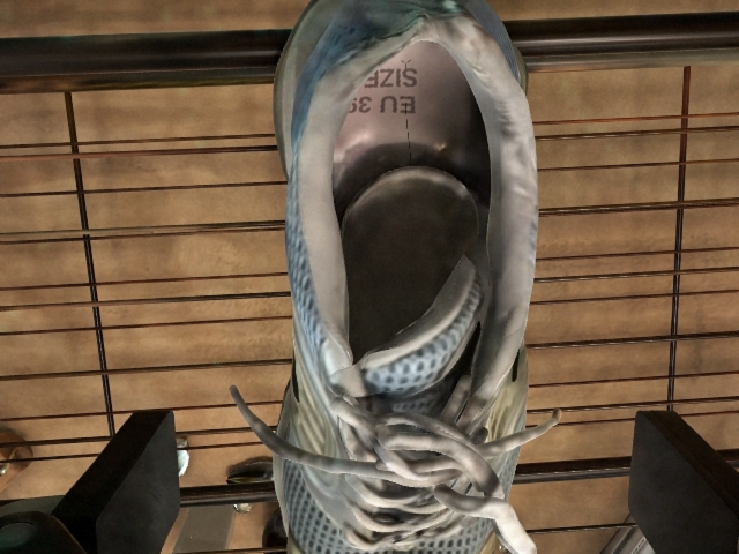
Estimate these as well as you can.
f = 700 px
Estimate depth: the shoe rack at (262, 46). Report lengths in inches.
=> 10.4 inches
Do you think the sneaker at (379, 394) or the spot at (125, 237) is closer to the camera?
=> the sneaker at (379, 394)
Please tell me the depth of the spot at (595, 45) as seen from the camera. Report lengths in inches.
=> 10.7 inches
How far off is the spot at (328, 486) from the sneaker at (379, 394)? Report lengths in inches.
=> 2.6 inches
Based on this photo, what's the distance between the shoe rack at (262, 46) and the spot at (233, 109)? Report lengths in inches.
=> 12.8 inches
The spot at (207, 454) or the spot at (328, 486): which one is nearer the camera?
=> the spot at (328, 486)
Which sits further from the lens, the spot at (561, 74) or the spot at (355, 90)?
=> the spot at (561, 74)
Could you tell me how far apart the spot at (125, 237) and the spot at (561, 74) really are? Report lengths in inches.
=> 14.7 inches
